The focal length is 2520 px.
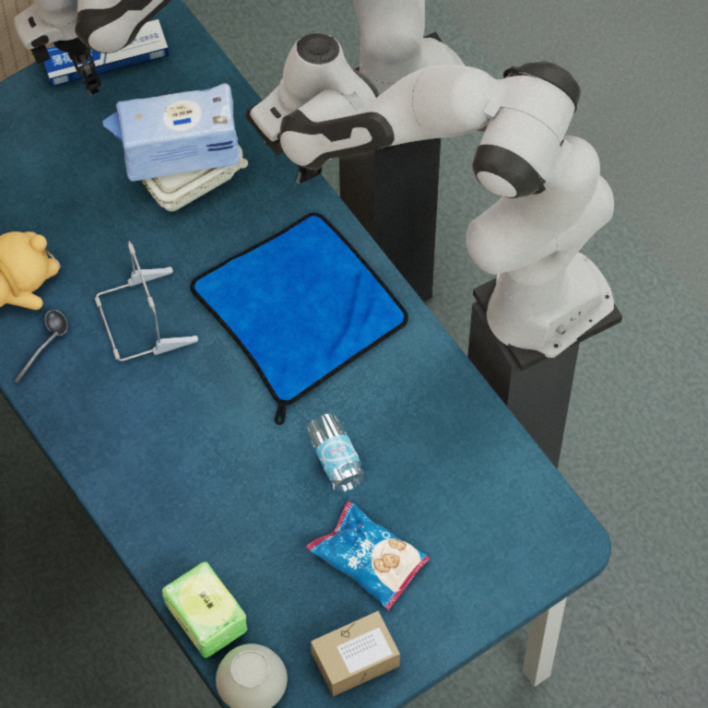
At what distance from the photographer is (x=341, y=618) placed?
4175 millimetres

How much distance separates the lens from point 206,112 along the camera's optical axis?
14.321ft

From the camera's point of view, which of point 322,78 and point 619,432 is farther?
point 619,432

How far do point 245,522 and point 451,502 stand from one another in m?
0.349

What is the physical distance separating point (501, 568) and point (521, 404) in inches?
17.15

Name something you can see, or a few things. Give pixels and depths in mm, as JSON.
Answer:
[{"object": "blue snack bag", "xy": [391, 570], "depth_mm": 4173}, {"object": "wire stand", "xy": [188, 340], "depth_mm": 4390}, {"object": "light blue wipes pack", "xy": [147, 126], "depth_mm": 4356}, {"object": "green tissue pack", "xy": [185, 599], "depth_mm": 4113}, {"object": "blue towel", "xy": [278, 297], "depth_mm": 4432}, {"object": "yellow plush toy", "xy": [20, 267], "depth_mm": 4364}]

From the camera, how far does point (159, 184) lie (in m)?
4.452

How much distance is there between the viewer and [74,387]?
14.313ft

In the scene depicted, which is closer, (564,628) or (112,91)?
(112,91)

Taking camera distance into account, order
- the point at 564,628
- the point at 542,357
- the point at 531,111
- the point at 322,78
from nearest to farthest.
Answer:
the point at 531,111, the point at 322,78, the point at 542,357, the point at 564,628

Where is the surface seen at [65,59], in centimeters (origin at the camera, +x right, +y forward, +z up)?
(-52.8, 462.2, 54.0)

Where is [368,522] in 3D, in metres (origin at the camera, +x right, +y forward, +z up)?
(0.024, 4.216, -0.281)

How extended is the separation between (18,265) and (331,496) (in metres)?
0.677

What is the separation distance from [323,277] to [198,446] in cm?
38.6

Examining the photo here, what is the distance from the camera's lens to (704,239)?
5.308 metres

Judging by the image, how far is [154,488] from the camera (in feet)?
14.039

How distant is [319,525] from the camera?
4248 millimetres

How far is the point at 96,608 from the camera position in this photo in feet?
16.233
